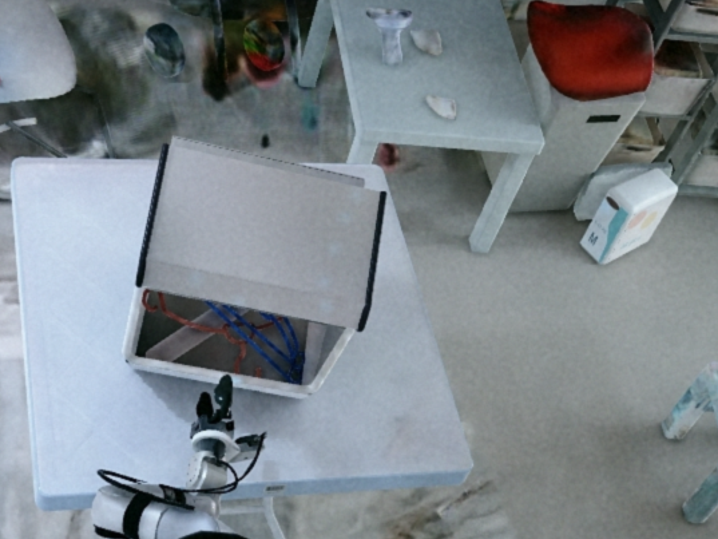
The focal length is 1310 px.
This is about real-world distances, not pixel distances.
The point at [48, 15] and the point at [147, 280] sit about 190 centimetres from each other.
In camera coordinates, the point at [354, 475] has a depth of 231 centimetres.
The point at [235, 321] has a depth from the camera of 246 centimetres.
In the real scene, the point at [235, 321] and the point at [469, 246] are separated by 144 centimetres, point to point.
